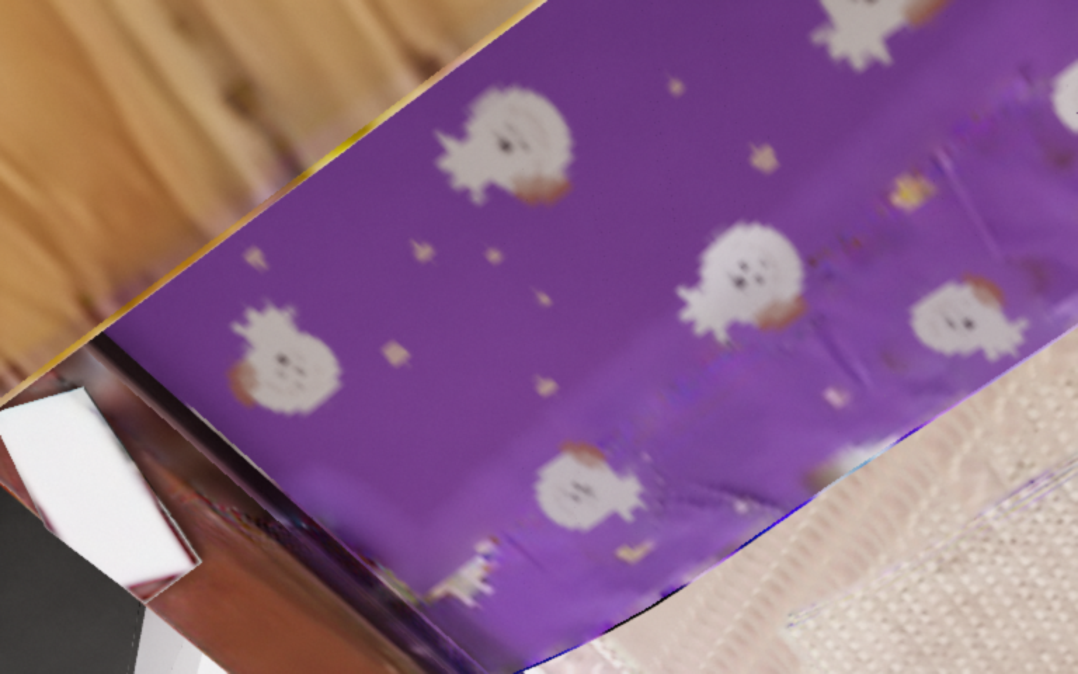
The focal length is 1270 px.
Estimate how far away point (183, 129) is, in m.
0.144
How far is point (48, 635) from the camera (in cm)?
61.4
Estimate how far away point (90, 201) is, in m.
0.148
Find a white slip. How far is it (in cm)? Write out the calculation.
Location: (72, 444)
Edge pixels: (28, 403), (158, 594)
Size in pixels = sqrt((158 - 28)^2 + (594 - 403)^2) = 231 px
True size: about 9.7 cm
Distance = focal length * true size / size in pixels = 1270 * 9.7 / 231 = 53.3 cm
